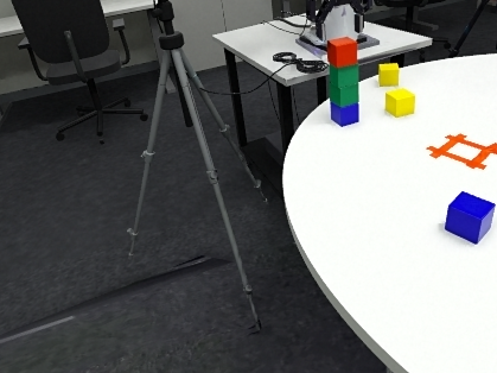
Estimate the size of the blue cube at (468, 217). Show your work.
Actual span ≈ 7.0 cm
Opposite edges: (447, 208), (490, 226)
Span in the image = √((490 - 447)² + (226 - 208)²) = 47 px
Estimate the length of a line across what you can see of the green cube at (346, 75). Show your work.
Actual span ≈ 6.2 cm
Opposite edges: (329, 75), (357, 75)
Span in the image = 357 - 329 = 28 px
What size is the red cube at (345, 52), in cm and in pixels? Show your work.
Actual span ≈ 6.3 cm
Opposite edges: (327, 52), (357, 52)
Span in the image = 357 - 327 = 30 px
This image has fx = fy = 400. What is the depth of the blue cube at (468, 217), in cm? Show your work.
Distance = focal length × actual span / span in the image = 400 × 7.0 / 47 = 59.6 cm
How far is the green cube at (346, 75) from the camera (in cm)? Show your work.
Distance = focal length × actual span / span in the image = 400 × 6.2 / 28 = 88.6 cm
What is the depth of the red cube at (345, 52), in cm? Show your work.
Distance = focal length × actual span / span in the image = 400 × 6.3 / 30 = 84.0 cm
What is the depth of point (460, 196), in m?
0.611
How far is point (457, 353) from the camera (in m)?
0.456
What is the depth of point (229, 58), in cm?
194.0
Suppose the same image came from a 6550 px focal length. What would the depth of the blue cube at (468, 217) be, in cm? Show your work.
Distance = focal length × actual span / span in the image = 6550 × 7.0 / 47 = 975.5 cm
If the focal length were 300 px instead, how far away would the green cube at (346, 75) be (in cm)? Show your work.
Distance = focal length × actual span / span in the image = 300 × 6.2 / 28 = 66.4 cm
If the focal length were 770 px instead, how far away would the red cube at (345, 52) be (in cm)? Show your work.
Distance = focal length × actual span / span in the image = 770 × 6.3 / 30 = 161.7 cm
